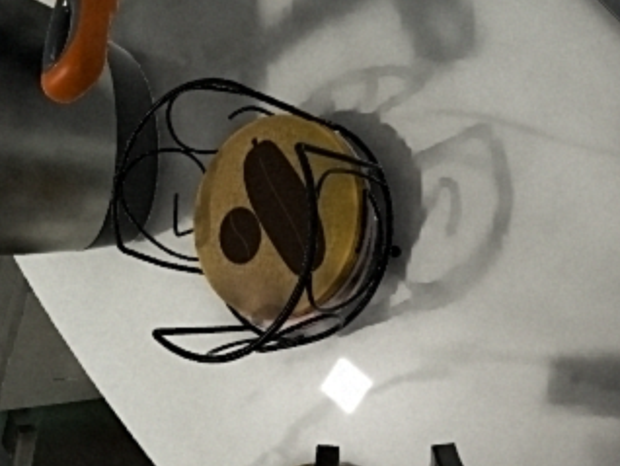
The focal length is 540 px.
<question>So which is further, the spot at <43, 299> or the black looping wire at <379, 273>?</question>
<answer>The spot at <43, 299></answer>
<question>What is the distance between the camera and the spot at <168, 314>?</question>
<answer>Roughly 33.3 centimetres</answer>
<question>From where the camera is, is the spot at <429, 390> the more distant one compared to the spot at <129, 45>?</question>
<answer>No</answer>
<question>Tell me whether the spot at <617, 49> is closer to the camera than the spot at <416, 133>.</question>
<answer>Yes</answer>
